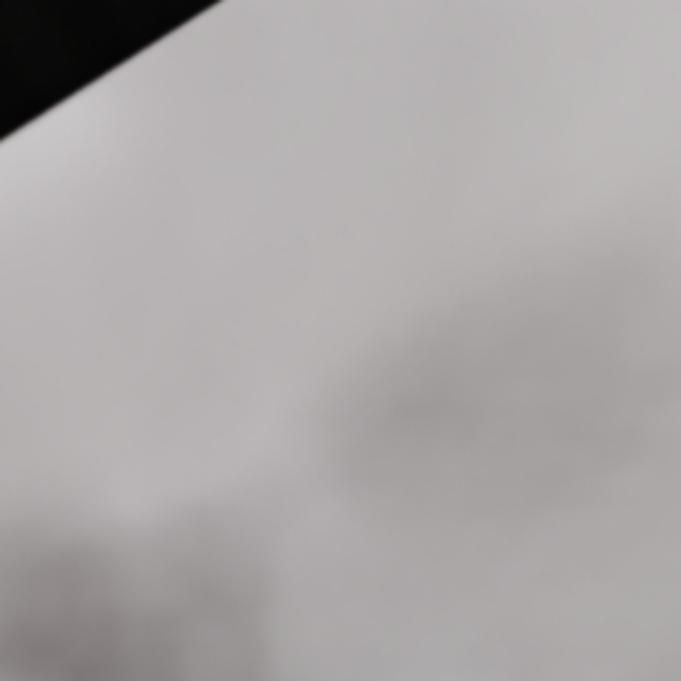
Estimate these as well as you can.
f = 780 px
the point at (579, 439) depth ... 14cm
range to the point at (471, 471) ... 14cm
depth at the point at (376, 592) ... 15cm
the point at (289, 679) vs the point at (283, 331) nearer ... the point at (283, 331)
